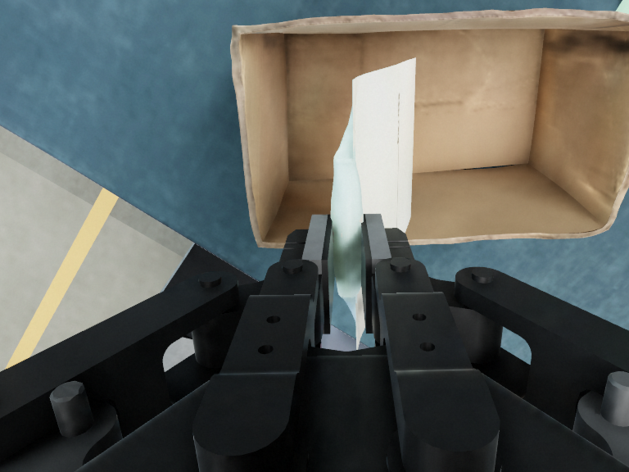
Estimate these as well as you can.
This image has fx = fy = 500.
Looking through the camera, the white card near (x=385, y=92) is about 189mm away.
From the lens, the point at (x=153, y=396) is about 101mm away.
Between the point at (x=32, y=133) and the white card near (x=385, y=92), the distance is 395mm.
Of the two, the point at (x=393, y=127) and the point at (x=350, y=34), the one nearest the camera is the point at (x=393, y=127).
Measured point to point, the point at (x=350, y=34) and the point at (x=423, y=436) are 403mm apart.
